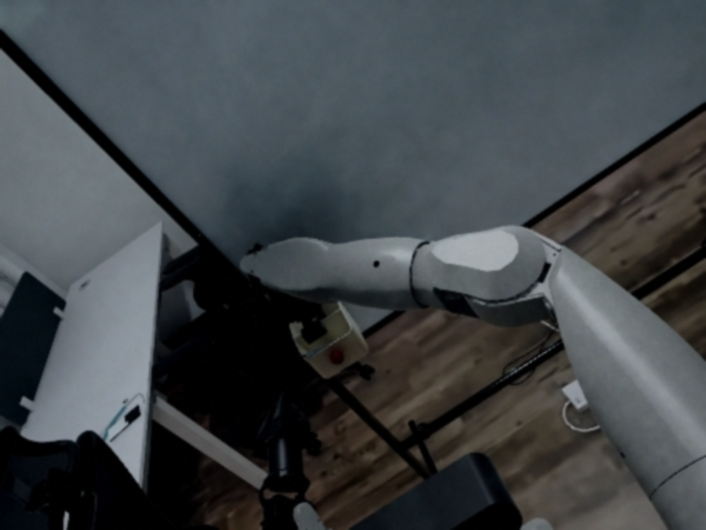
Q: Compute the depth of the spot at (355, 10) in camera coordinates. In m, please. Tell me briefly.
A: Looks like 0.82 metres.
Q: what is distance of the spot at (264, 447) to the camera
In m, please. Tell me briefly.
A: Looks like 0.84 metres.
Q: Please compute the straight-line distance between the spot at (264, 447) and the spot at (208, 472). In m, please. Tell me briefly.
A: About 1.73 metres, straight-line.
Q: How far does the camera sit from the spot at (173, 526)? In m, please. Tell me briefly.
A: 1.41 metres.
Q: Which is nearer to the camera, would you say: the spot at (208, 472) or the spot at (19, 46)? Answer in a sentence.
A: The spot at (19, 46) is closer.
